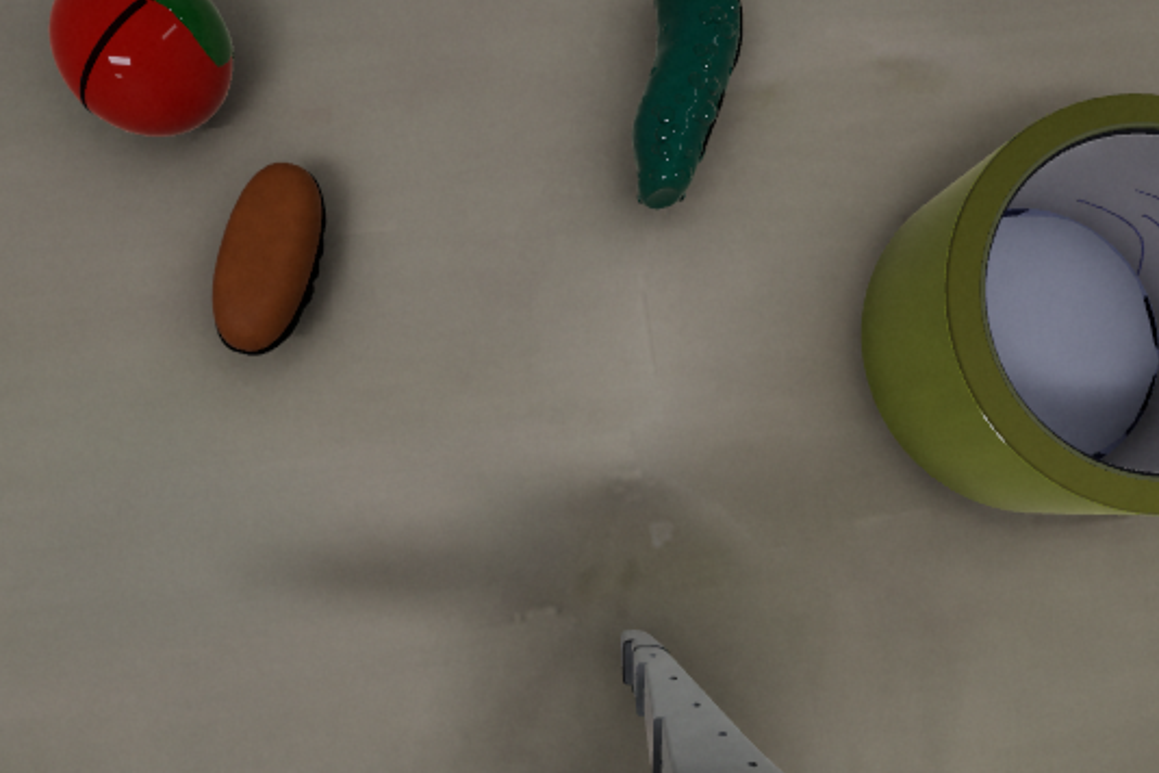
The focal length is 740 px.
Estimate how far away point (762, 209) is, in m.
0.214
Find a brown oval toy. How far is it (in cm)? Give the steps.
Position in the image: (250, 294)
Edges: (249, 355), (288, 163)
Size in the image = √((288 - 249)² + (355 - 163)²) = 196 px
Actual size ≈ 5.0 cm
Depth = focal length × actual size / size in the image = 740 × 5.0 / 196 = 18.9 cm
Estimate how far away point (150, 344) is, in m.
0.202
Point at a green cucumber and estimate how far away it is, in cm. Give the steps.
Position in the image: (708, 37)
Edges: (649, 72), (729, 81)
Size in the image = √((729 - 649)² + (81 - 72)²) = 81 px
Actual size ≈ 2.1 cm
Depth = focal length × actual size / size in the image = 740 × 2.1 / 81 = 19.2 cm
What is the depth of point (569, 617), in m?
0.203
